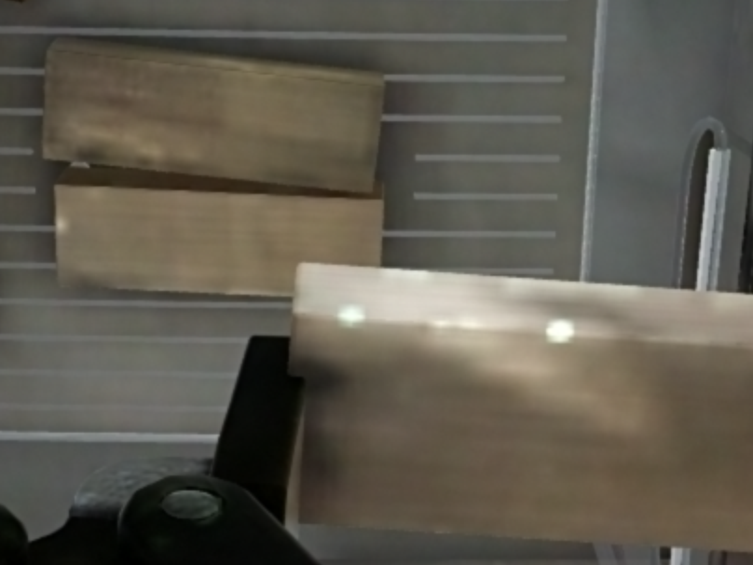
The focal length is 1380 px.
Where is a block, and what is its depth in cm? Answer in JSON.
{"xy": [107, 94], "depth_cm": 30.7}
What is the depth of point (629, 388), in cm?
14.5
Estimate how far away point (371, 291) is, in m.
0.15
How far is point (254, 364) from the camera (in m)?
0.15
